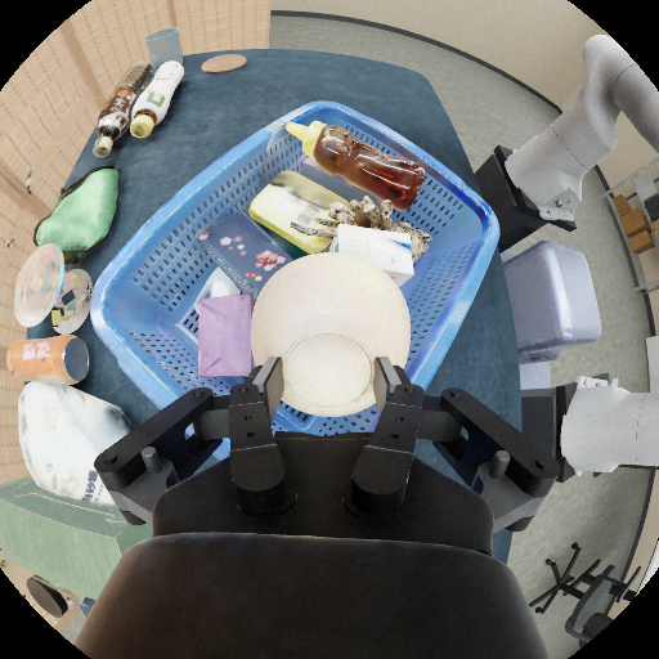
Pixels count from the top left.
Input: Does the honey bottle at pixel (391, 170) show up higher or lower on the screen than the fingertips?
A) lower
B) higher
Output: B
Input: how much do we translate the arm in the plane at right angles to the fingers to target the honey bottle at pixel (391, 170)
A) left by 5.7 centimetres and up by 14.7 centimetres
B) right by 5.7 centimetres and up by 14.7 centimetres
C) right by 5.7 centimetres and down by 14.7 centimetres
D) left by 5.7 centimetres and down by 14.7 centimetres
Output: B
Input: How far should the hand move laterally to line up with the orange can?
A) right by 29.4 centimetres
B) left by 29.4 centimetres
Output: B
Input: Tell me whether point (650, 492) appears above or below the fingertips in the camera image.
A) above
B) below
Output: B
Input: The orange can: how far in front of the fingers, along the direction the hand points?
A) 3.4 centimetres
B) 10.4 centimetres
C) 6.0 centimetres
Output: A
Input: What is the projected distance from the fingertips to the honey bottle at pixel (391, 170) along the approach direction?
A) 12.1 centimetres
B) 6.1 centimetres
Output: A
